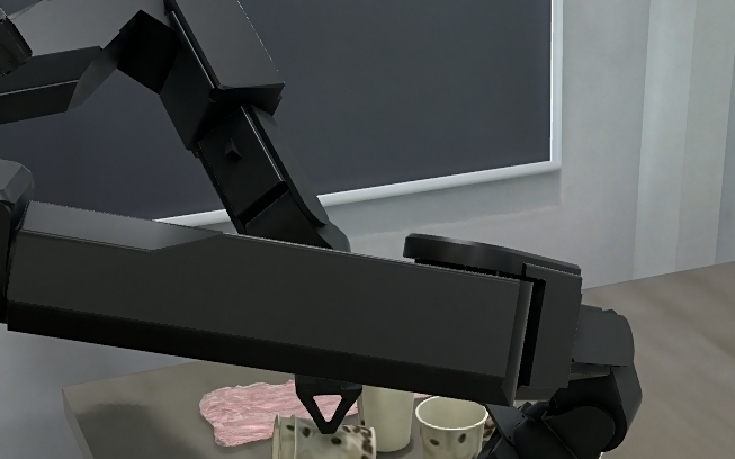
- the spot at pixel (194, 390) depth from viewpoint: 174 cm
- the spot at pixel (214, 272) depth: 89 cm
- the spot at pixel (182, 55) depth value: 142 cm
